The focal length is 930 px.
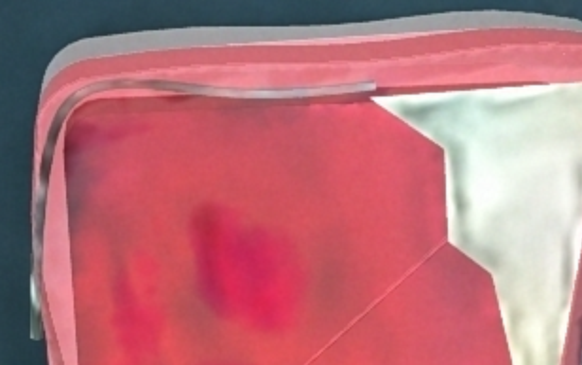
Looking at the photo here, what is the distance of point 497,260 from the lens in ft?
0.435

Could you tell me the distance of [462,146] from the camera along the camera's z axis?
125mm

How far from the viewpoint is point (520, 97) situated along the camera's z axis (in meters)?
0.124

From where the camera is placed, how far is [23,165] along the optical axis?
13.9cm

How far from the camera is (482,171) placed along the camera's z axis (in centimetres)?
12.7

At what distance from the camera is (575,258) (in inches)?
5.32

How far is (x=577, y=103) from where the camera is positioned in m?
0.125

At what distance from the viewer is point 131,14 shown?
5.27 inches

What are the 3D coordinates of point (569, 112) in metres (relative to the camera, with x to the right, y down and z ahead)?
(0.038, -0.009, 0.126)

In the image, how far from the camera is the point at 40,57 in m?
0.134
